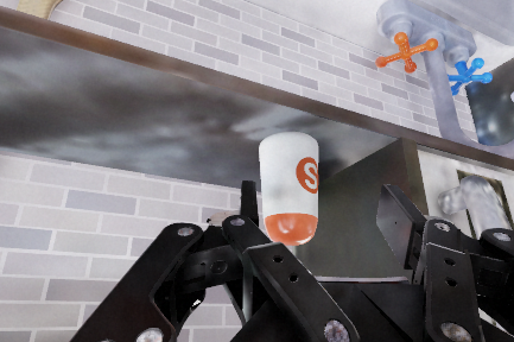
> In the wrist image, what vertical offset does the cross-shaped tap handle near x=408, y=51 have from the end effector's pointing axis? A rough figure will do.
Up by 2 inches
> please estimate depth for the cross-shaped tap handle near x=408, y=51
A rough figure will do.
~14 inches
> What lateral correction lines the TCP up with the blue tap handle near x=464, y=71? A rough figure will do.
Right by 8 inches
> lateral delta fingertips to the cross-shaped tap handle near x=408, y=51
A rough figure will do.
Right by 5 inches
> Lateral shift needed to align the end effector with the faucet near x=449, y=114? A rough figure will do.
Right by 6 inches
> In this picture, how far from the camera is the blue tap handle near x=464, y=71? A rough figure will do.
~15 inches
> Verify: TCP axis passes within 0.73 inches of the white shaker near x=299, y=178.
Yes
